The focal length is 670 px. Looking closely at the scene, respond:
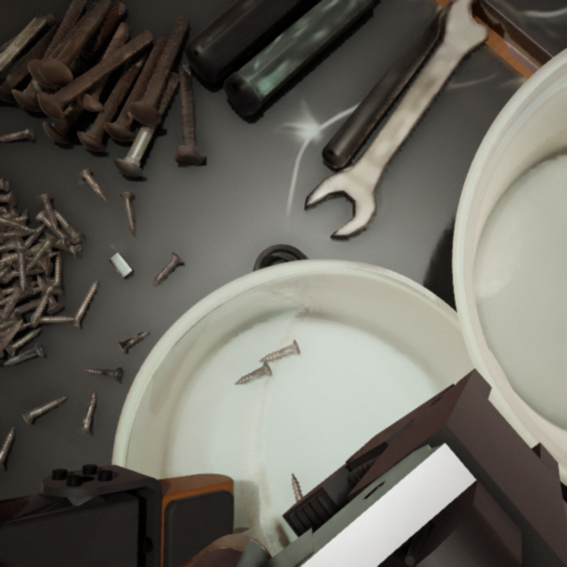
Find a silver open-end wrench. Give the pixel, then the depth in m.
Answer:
[367, 168], 0.295 m

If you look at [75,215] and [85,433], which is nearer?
[85,433]

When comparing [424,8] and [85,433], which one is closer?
[85,433]

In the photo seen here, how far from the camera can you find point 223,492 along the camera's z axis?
0.608 feet

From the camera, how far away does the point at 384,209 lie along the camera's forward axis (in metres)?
0.298

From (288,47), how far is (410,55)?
55 millimetres

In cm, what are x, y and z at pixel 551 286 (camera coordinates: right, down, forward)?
(11.2, 0.1, 28.2)

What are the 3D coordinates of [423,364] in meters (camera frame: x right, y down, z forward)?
(0.059, 0.034, 0.283)

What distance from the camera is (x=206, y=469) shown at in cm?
28.1

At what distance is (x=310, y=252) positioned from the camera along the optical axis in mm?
297

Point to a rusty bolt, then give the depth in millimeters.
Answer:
(50, 73), 284 millimeters

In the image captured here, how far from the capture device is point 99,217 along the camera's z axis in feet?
1.002

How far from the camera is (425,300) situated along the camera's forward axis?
0.773 ft

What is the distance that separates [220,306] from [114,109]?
0.402ft

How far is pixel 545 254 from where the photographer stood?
283 millimetres

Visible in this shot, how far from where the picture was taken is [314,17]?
0.962ft

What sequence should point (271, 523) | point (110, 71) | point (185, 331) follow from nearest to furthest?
1. point (185, 331)
2. point (271, 523)
3. point (110, 71)

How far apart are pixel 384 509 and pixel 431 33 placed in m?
0.272

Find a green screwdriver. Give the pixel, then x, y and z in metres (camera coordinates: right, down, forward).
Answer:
(264, 76), at (-0.008, -0.090, 0.292)

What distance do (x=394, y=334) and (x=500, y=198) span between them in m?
0.074

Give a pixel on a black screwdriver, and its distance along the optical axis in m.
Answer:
(229, 40), 0.294 m

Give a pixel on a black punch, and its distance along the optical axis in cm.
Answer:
(412,60), 29.9 cm
